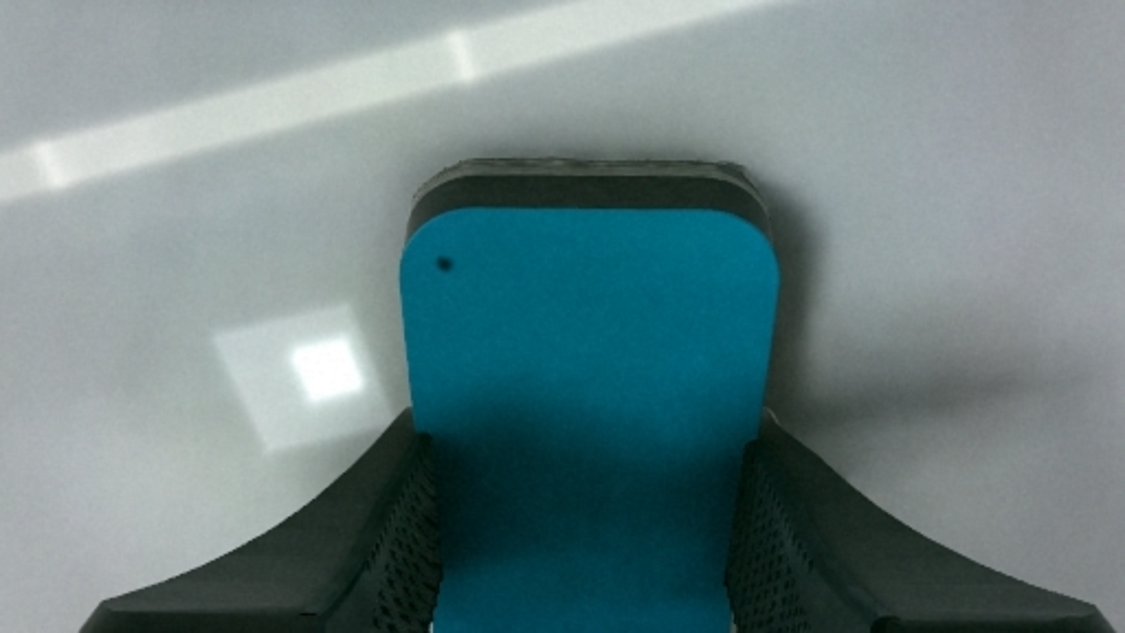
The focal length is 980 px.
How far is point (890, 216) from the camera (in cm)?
14.3
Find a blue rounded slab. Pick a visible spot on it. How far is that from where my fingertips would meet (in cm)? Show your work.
Where the fingertips would meet: pixel (583, 473), depth ≈ 15.6 cm
Blue rounded slab: pixel (528, 343), depth ≈ 13.1 cm
Ahead = object depth − fingertip depth = 13.1 − 15.6 = -2.5 cm
Right of the fingertips ≈ -0.8 cm
Down from the fingertips ≈ -2.1 cm
Distance = √(ahead² + right² + down²) = √((-2.5)² + (-0.8)² + (-2.1)²) = 3.4 cm
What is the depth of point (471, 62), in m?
0.133
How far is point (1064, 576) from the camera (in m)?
0.174
